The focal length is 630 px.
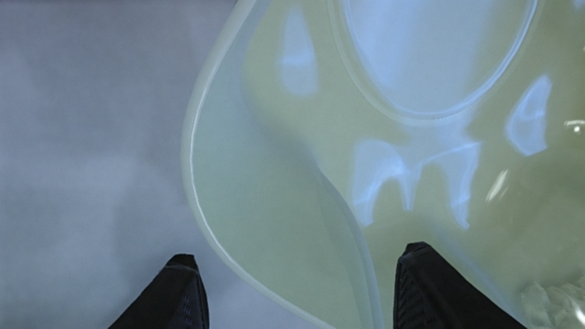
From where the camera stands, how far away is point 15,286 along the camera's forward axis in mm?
125

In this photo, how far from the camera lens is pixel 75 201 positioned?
0.417ft

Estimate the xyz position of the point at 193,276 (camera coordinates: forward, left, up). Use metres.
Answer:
(0.107, 0.017, -0.019)

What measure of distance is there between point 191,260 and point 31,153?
3.7 centimetres

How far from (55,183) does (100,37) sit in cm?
3.0

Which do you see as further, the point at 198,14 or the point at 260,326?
the point at 260,326

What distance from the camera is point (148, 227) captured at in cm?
13.9

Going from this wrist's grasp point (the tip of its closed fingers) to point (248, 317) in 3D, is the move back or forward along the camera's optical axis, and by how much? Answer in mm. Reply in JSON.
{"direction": "forward", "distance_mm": 46}

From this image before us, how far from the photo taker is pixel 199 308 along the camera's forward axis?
114 millimetres

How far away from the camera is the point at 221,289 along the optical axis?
0.512 feet

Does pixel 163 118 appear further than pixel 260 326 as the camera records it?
No

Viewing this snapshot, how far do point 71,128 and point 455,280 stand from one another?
0.253 ft

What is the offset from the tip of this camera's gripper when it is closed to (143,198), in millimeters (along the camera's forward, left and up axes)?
(18, 33, 16)

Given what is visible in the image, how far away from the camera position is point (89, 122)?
125mm

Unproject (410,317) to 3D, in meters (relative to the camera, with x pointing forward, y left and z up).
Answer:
(0.103, -0.019, -0.025)

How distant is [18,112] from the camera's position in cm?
11.6

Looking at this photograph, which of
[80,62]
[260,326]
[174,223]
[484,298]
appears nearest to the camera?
[484,298]

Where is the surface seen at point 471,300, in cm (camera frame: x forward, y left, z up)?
(8.9, -2.5, -1.9)

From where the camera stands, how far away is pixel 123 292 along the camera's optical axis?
14.0 cm

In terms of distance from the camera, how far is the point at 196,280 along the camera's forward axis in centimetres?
11.2

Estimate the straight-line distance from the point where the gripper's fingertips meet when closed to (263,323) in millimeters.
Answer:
53

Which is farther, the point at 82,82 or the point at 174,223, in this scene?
the point at 174,223

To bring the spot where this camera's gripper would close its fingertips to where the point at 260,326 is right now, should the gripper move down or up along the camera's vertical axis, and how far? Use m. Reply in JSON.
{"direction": "down", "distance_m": 0.019}

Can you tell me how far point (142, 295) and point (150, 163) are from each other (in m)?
0.043

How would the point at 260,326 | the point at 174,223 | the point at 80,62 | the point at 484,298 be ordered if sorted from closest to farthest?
the point at 484,298
the point at 80,62
the point at 174,223
the point at 260,326
